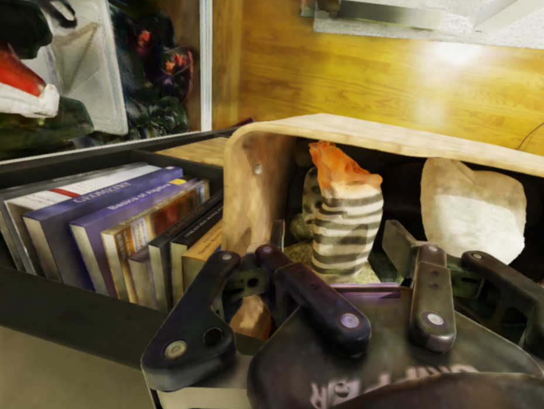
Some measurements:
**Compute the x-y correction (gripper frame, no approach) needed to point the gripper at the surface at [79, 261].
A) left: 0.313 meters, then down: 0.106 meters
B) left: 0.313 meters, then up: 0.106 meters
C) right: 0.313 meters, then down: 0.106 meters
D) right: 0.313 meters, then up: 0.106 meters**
A)

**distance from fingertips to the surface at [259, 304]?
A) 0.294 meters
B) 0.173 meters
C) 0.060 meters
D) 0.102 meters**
B)

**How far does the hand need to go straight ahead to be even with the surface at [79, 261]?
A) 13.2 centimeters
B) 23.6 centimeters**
A)

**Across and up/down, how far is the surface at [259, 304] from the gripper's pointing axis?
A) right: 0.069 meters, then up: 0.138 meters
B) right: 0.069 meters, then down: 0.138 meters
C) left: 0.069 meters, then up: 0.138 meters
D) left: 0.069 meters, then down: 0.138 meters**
D)

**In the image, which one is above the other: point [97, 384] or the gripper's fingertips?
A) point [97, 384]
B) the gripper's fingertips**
B)

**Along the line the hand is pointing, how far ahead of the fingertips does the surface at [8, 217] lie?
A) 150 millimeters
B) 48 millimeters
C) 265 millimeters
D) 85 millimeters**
A)

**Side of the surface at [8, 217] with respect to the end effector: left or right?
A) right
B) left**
B)

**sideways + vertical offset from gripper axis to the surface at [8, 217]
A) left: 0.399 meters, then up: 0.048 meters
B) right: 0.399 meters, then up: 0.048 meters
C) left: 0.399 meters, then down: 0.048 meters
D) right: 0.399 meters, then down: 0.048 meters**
C)

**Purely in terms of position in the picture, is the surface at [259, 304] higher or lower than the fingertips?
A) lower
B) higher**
A)

